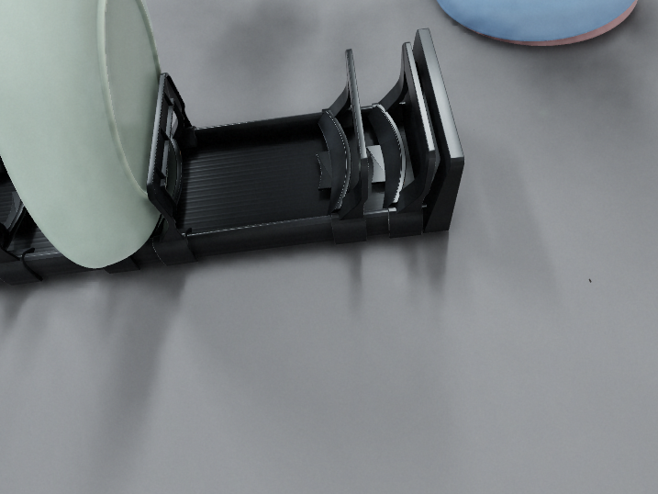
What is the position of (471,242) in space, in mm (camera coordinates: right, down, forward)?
(102, -3, 287)

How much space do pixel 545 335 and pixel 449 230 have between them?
0.095 meters

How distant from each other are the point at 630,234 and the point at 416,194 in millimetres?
155

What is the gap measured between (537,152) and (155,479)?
34.5 centimetres

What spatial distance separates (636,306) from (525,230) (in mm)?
83

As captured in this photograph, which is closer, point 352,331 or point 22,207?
point 352,331

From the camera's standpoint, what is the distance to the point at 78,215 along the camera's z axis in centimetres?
19.0

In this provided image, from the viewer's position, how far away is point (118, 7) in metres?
0.221

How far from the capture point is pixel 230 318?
28.5cm

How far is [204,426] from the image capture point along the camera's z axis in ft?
0.834

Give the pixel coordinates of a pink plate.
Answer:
(577, 38)

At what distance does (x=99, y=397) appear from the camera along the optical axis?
0.272m

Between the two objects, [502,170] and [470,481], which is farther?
[502,170]

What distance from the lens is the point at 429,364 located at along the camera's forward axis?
25.2 cm

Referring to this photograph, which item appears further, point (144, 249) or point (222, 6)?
point (222, 6)

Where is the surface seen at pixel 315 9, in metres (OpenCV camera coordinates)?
(-0.013, -0.242, 0.431)

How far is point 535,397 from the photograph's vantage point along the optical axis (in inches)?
9.24

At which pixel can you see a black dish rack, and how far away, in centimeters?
(241, 174), 33.5 centimeters

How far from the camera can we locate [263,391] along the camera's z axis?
259mm
